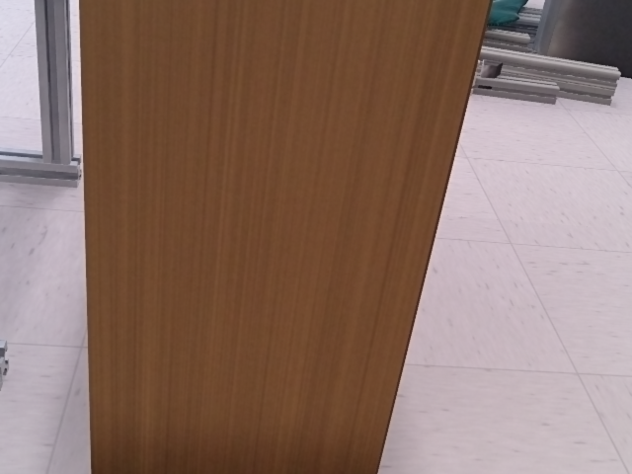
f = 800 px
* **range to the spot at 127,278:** 63.2 cm.
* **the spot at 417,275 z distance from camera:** 65.0 cm.
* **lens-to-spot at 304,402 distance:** 71.6 cm.
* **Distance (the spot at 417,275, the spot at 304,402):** 16.3 cm.
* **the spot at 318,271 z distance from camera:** 64.1 cm.
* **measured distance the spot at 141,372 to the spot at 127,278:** 9.8 cm.
